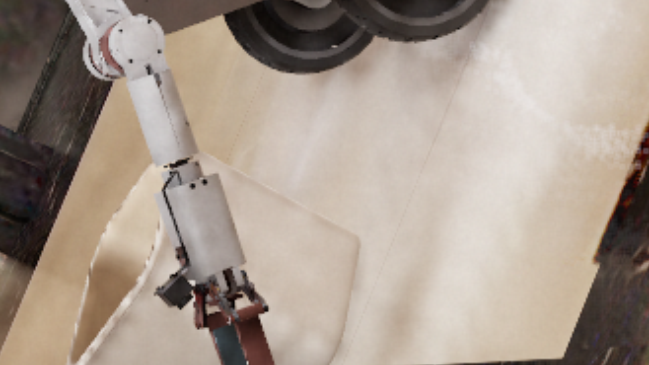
point (158, 348) depth (from camera) = 429 centimeters
3D distance between point (275, 0) and point (247, 206) = 32 centimeters
distance from point (125, 285) to point (158, 348) = 17 centimeters
point (275, 0) depth estimate = 456 centimeters
